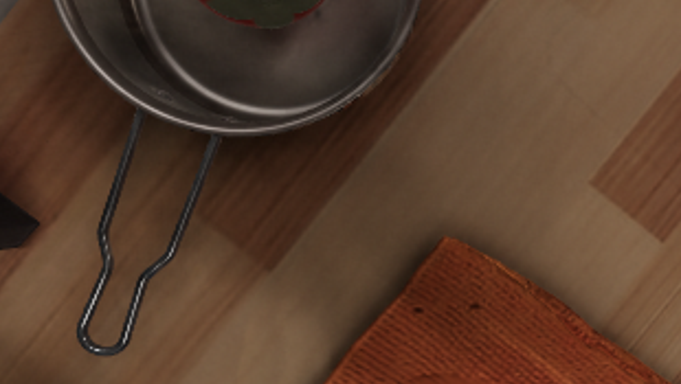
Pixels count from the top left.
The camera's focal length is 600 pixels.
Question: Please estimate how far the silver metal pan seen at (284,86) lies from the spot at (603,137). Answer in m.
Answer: approx 0.100 metres

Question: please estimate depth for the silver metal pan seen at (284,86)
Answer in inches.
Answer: It's roughly 7.8 inches from the lens.

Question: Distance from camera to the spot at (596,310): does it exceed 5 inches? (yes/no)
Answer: Yes.

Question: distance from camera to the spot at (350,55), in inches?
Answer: Maybe 7.5 inches.

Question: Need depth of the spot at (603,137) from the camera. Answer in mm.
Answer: 175 millimetres from the camera.

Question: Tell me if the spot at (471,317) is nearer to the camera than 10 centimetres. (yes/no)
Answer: No.

